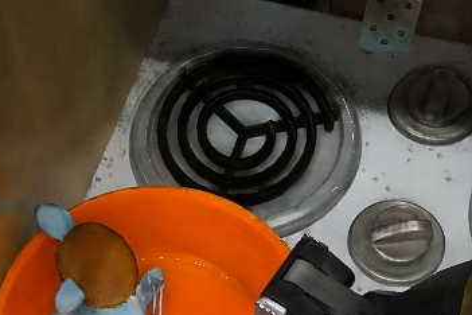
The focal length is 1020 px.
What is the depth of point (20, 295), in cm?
51.4
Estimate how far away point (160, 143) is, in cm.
58.7
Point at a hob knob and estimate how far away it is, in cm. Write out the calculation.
Pixel: (401, 245)
Edge pixels: (373, 222), (428, 249)
Size in the image = sqrt((428 - 373)^2 + (249 - 222)^2) = 61 px
Actual size ≈ 3.3 cm
Distance = focal length * actual size / size in the image = 1020 * 3.3 / 61 = 55.2 cm
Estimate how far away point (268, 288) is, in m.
0.34
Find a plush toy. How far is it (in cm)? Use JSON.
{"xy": [82, 303], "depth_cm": 51.9}
